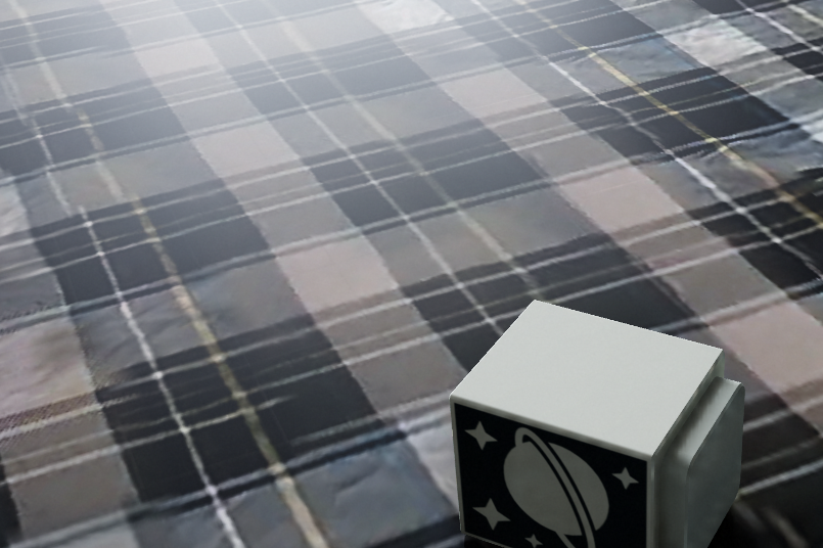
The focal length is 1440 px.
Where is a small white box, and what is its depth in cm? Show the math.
Position in the image: (668, 447)
Edge pixels: (451, 423), (743, 423)
Apparent size = 743 - 451 = 292 px
Real size ~ 4.9 cm
Depth = focal length * real size / apparent size = 1440 * 4.9 / 292 = 24.2 cm
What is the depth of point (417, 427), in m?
0.278
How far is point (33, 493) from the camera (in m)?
0.266
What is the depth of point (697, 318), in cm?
30.4
